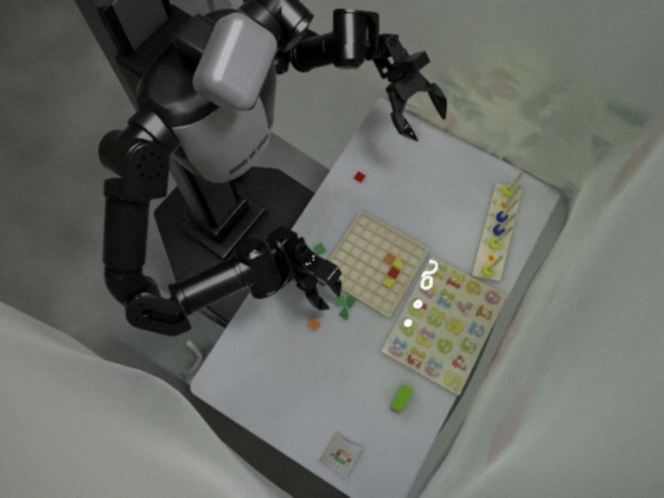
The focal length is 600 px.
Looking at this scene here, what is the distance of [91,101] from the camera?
2.716 meters

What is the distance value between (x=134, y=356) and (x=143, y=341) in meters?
0.729

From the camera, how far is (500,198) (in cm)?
171.1

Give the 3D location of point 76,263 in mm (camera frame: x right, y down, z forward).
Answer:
(-1048, 59, 2447)

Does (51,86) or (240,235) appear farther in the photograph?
(51,86)

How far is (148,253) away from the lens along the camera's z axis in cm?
245.9

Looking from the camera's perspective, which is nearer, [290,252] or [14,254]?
[290,252]

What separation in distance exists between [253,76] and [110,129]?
1.843 m

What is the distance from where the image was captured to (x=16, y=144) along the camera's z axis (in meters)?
2.641

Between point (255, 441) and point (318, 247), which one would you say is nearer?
point (318, 247)

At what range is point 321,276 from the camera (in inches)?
52.48

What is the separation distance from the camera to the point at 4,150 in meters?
2.632

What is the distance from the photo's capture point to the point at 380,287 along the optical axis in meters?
1.628

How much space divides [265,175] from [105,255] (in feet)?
3.721

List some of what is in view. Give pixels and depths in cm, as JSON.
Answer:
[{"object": "small picture card", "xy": [339, 450], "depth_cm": 148.6}, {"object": "wooden grid board", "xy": [353, 262], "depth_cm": 165.3}, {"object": "wooden peg stand", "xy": [487, 253], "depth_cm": 165.3}, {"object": "wooden number puzzle board", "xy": [439, 303], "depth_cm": 159.7}]

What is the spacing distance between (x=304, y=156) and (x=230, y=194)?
2.233 ft

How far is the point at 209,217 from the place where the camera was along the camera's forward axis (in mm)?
1980

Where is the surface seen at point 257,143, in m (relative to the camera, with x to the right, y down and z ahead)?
(-0.171, -0.242, 1.364)
